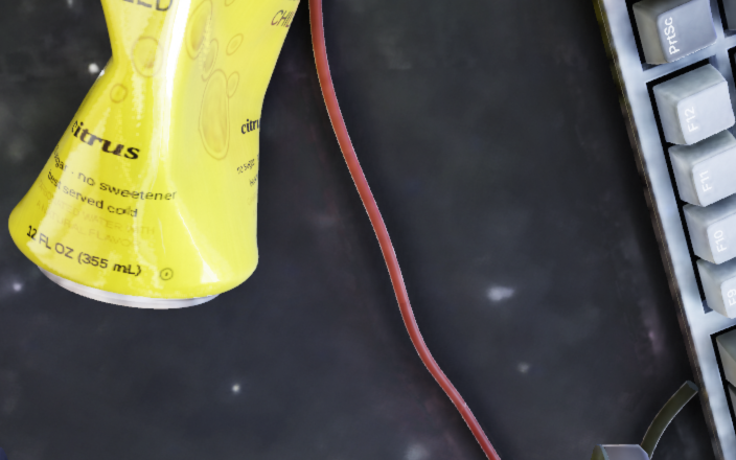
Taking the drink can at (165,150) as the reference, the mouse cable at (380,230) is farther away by 7.6 cm.
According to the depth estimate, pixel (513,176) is 25.7 cm from the camera.
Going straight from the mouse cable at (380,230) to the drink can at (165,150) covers 9.2 cm.
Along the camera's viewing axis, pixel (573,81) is 24.6 cm out.
